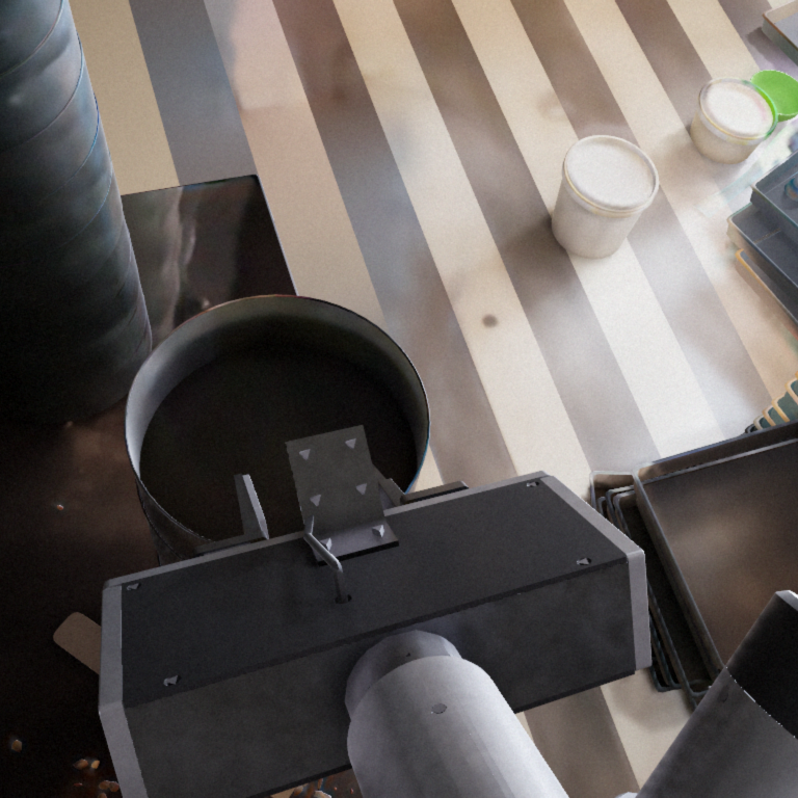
- What's the actual width of the white tub at [600, 176]?
- about 0.18 m
- Quick one: depth of the white tub at [600, 176]?
- about 1.87 m
